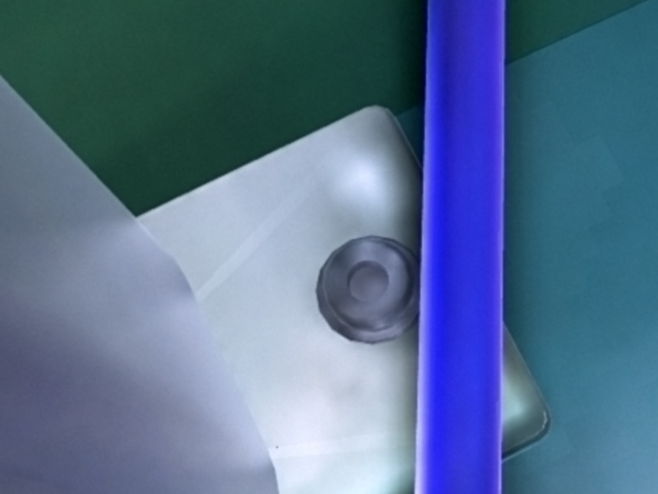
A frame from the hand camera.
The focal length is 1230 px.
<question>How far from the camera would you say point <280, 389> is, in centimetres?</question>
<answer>13.1 cm.</answer>
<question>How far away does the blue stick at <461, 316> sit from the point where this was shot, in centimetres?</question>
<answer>12.0 cm.</answer>
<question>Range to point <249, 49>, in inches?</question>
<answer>5.8 in.</answer>
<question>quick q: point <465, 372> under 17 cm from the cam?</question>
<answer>Yes.</answer>
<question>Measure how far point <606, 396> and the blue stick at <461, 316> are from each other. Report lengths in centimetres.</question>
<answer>2.1 cm.</answer>
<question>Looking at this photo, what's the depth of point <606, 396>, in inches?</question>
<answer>5.1 in.</answer>
